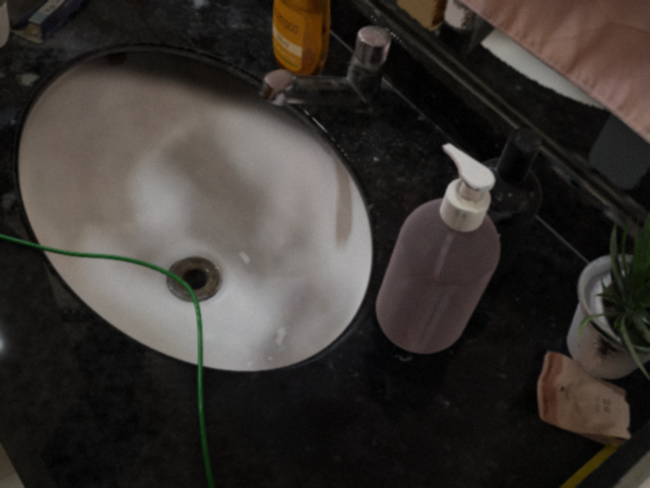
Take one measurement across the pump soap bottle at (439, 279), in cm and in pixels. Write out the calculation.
Real size ~ 6.9 cm
Edges: (390, 262), (481, 294)
Size in the image = sqrt((481 - 390)**2 + (294 - 262)**2) = 96 px
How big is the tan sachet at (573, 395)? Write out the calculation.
Real size ~ 7.1 cm
Edges: (537, 381), (629, 417)
Size in the image = sqrt((629 - 537)**2 + (417 - 381)**2) = 99 px
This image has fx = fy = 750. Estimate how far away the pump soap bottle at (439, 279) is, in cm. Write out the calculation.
Distance from the camera = focal length * real size / size in the image = 750 * 6.9 / 96 = 53.9 cm
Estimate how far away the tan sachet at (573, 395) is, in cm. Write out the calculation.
Distance from the camera = focal length * real size / size in the image = 750 * 7.1 / 99 = 53.8 cm
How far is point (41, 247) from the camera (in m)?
0.614
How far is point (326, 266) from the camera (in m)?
0.760
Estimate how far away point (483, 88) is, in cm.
69.9
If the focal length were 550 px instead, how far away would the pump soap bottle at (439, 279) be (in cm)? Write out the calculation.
Distance from the camera = focal length * real size / size in the image = 550 * 6.9 / 96 = 39.5 cm
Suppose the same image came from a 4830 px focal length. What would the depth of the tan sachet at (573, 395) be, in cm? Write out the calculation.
Distance from the camera = focal length * real size / size in the image = 4830 * 7.1 / 99 = 346.4 cm
